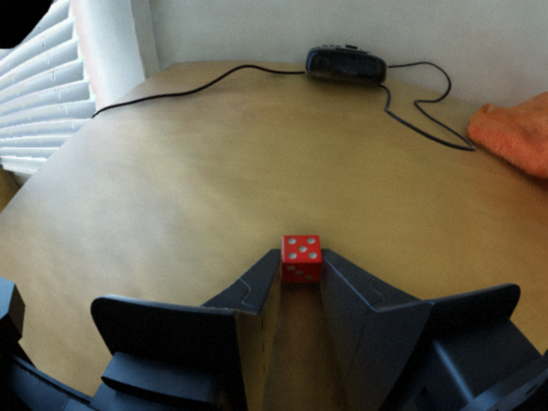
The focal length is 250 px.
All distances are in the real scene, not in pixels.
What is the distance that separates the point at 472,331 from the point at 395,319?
0.68 inches

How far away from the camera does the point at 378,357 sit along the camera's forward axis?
4.9cm

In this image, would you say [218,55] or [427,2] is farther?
[218,55]

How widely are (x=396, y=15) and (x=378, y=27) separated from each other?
0.122 ft

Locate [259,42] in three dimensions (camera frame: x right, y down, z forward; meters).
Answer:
(-0.024, -0.262, 0.347)

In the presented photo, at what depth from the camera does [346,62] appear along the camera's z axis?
268 mm

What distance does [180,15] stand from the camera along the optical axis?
322mm

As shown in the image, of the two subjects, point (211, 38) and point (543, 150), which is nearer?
point (543, 150)

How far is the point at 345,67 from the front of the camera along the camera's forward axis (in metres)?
0.272

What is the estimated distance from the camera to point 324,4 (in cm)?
28.3

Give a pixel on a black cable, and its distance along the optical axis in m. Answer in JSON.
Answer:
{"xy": [394, 116], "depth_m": 0.181}

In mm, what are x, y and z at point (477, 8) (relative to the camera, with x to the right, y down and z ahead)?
(311, -302, 207)

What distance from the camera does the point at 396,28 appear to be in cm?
28.2

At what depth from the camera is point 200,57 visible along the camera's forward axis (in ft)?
1.244

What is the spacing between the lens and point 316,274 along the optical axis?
98mm

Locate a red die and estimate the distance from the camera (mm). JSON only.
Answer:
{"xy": [305, 265], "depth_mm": 94}

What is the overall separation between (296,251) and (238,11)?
39.1 centimetres

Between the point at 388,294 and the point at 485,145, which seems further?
the point at 485,145

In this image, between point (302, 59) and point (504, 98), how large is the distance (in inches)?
15.03
